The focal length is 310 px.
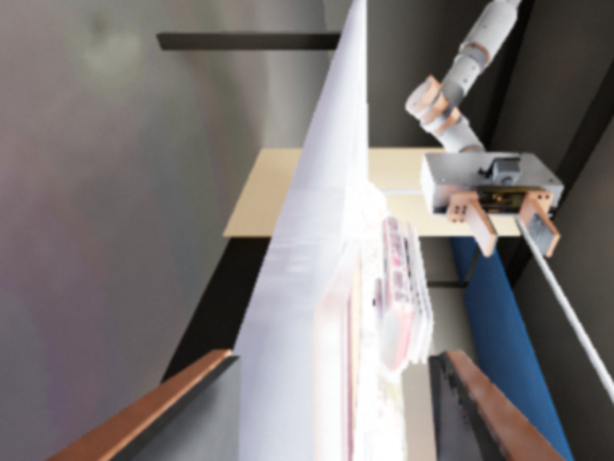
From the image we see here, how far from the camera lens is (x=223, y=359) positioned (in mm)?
78

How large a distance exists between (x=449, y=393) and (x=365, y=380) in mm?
592

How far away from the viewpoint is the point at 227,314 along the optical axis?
1.68 meters

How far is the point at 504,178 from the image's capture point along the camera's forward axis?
277 mm

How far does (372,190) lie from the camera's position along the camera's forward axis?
660 mm

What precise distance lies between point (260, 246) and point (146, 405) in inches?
76.15

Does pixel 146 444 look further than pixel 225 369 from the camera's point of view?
No

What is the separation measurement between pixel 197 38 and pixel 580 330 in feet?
6.15

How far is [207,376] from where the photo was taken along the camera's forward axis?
0.07 m

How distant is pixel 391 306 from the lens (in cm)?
67.9

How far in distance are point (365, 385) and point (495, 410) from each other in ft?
1.99

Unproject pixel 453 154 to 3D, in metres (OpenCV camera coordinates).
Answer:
(0.195, -0.101, 0.363)

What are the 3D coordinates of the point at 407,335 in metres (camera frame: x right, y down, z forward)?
(0.259, 0.245, 0.733)

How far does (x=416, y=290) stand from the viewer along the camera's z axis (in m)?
0.74

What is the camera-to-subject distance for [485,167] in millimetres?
329

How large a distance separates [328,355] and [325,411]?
0.69 inches

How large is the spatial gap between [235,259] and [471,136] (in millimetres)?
1679

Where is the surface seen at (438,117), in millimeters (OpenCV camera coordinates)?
(214, -181, 441)

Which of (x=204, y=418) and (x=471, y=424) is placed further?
(x=204, y=418)

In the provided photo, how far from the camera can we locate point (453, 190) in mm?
313

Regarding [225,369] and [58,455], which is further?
[225,369]
